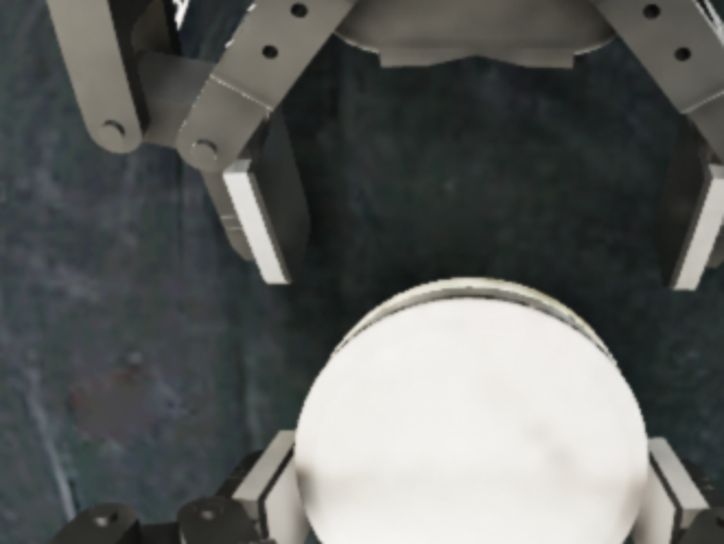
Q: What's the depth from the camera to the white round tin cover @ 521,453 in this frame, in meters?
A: 0.12
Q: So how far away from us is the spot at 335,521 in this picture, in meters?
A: 0.13
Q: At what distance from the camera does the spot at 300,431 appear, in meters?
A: 0.13
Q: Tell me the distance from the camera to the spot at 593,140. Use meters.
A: 0.16
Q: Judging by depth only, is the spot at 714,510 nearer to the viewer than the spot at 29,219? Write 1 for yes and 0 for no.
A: 1
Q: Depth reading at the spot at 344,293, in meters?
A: 0.18
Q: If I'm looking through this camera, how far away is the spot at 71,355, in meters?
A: 0.20
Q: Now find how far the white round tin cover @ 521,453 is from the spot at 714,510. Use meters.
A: 0.04
